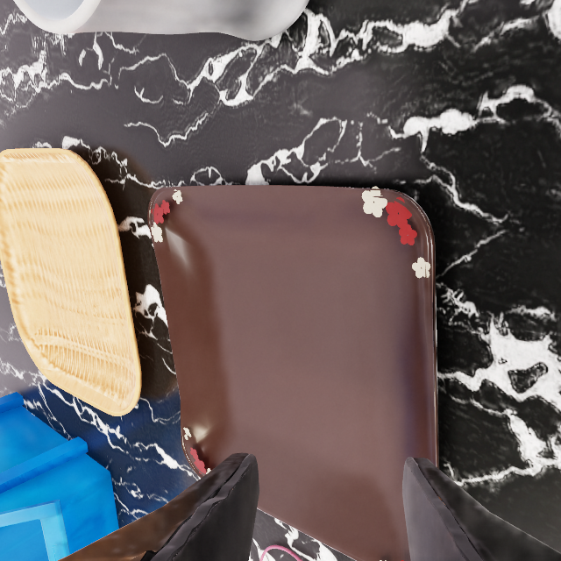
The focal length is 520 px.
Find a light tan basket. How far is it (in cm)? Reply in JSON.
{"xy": [85, 312], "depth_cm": 41.4}
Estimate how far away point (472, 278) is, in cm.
20.6
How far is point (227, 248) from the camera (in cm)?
28.8
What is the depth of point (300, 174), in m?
0.248
